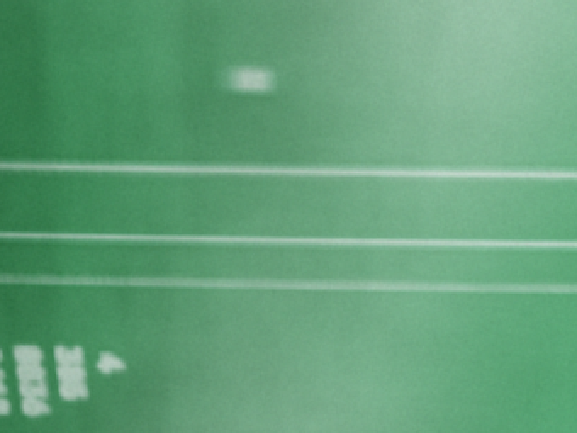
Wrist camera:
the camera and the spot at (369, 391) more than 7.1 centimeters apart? yes
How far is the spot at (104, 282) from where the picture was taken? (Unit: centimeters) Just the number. 8.9
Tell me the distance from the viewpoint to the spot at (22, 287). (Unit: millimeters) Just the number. 90
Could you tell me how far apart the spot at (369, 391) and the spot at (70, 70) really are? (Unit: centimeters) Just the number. 3.2
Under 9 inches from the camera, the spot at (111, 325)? yes
